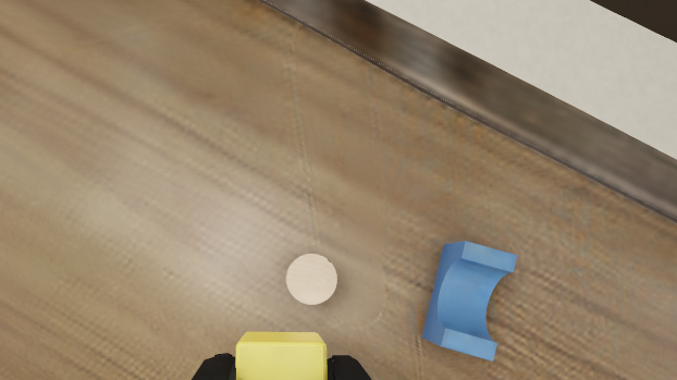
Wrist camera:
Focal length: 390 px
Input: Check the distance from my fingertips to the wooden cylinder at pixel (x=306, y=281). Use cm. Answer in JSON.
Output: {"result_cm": 8.0}
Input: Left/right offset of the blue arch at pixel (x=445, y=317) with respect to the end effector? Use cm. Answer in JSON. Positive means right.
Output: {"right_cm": 9.6}
